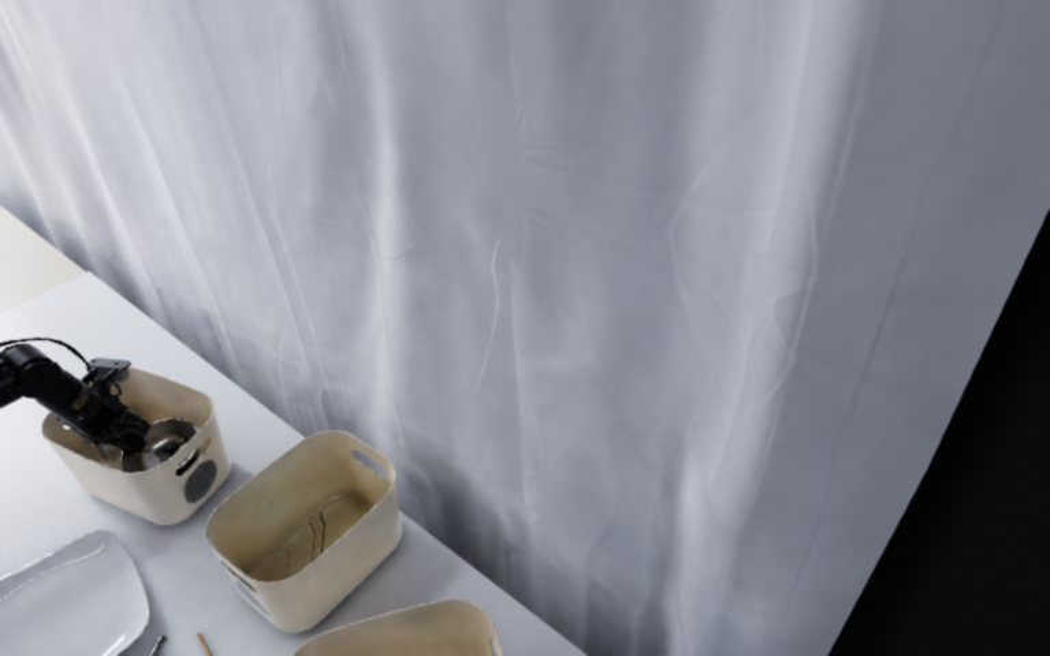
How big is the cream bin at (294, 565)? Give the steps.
True size ≈ 26.4 cm
Edges: (238, 591), (384, 456)
Size in pixels = √((384 - 238)² + (591 - 456)²) = 199 px
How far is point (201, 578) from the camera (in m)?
1.166
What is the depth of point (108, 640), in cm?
108.9
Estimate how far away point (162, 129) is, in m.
1.276
